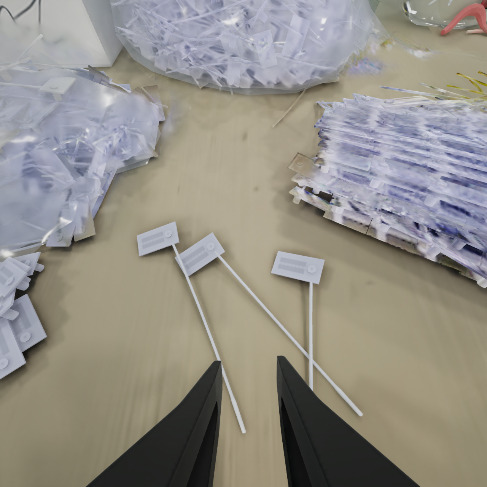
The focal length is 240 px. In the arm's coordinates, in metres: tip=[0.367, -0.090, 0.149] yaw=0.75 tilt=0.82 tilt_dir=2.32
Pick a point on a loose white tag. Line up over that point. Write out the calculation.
Loose white tag: pixel (298, 271)
Going straight down, the gripper lands at: (250, 376)
Error right in the picture ≈ 0.039 m
Error up in the picture ≈ 0.073 m
Picture right, in the arm's axes = (cos(yaw), sin(yaw)) = (cos(0.75), sin(0.75)) = (0.732, 0.682)
Picture up, in the arm's axes = (-sin(yaw), cos(yaw)) = (-0.682, 0.732)
Move = error right × picture right + error up × picture up = 0.039 × (0.732, 0.682) + 0.073 × (-0.682, 0.732) = (-0.021, 0.080) m
New position = tip + move = (0.367, -0.090) + (-0.021, 0.080) = (0.346, -0.010) m
Distance to move = √((-0.021)² + 0.080²) = 0.083 m
Lined up to begin with (within 0.02 m)? 0.083 ≥ 0.02, so no
